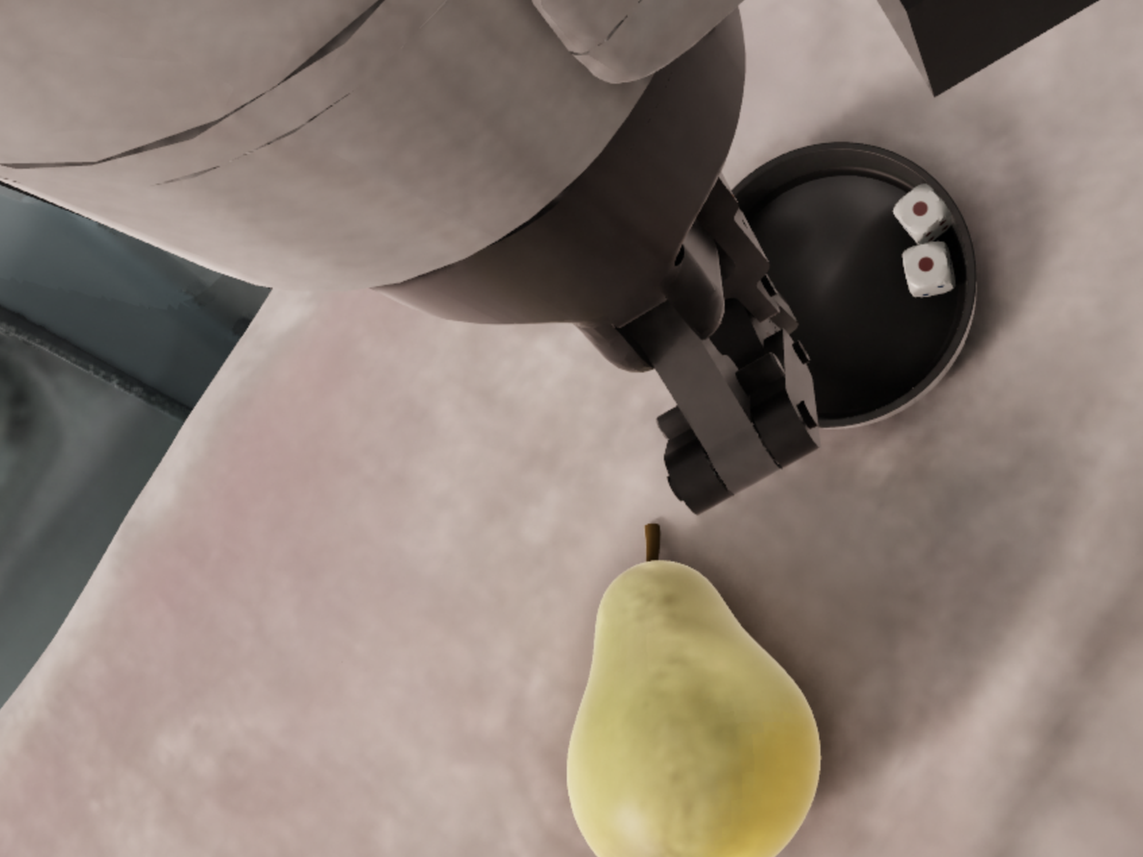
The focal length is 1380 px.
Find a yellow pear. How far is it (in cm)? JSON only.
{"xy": [647, 737], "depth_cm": 33.8}
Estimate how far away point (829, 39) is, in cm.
41.8
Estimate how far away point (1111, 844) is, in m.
0.364
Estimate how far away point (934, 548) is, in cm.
38.9
